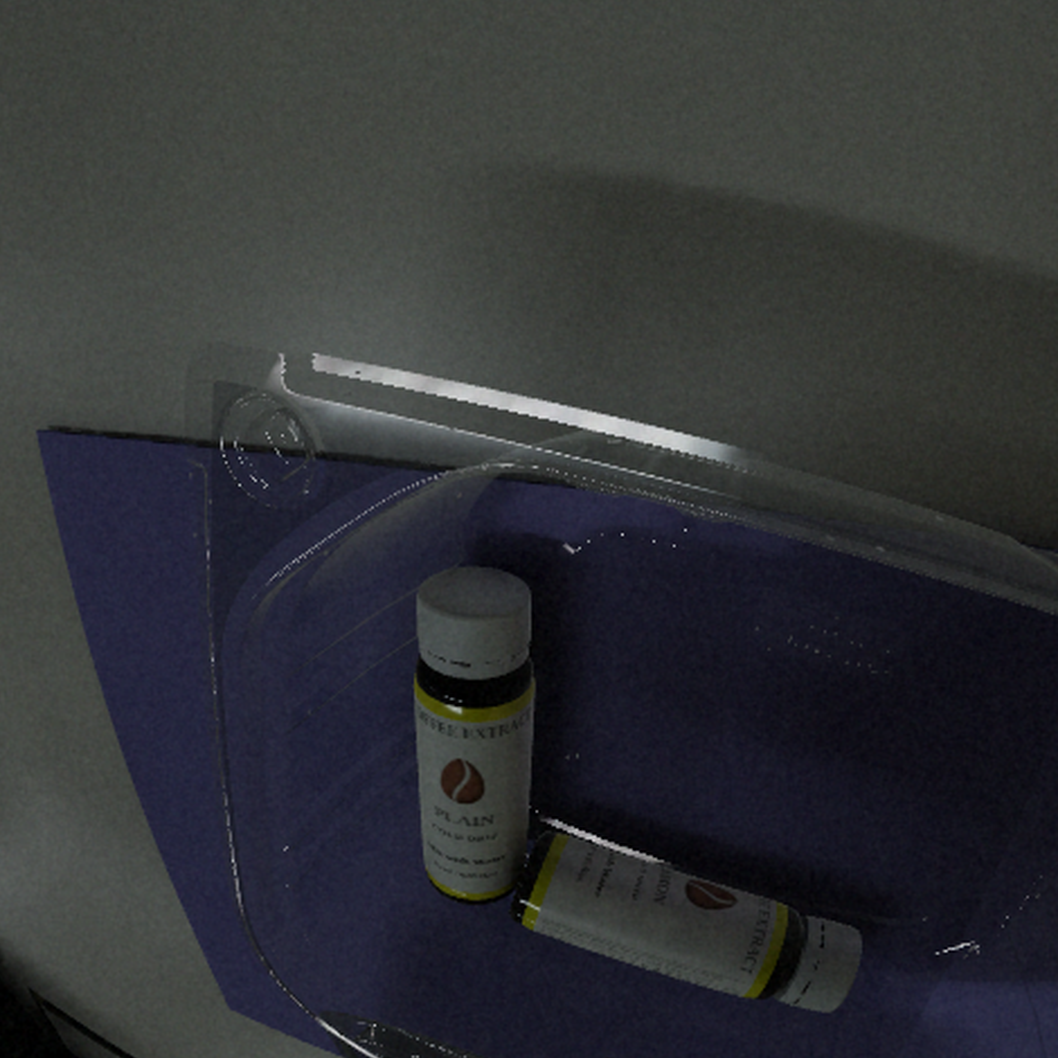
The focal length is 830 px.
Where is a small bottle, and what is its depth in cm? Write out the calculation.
Pixel: (489, 863)
Endpoints: (419, 779), (531, 779)
Apparent size = 531 - 419 = 112 px
Actual size ~ 2.3 cm
Distance from the camera = focal length * actual size / apparent size = 830 * 2.3 / 112 = 17.0 cm
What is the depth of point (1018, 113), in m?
0.103
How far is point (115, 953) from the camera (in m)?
0.330
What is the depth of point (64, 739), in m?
0.261
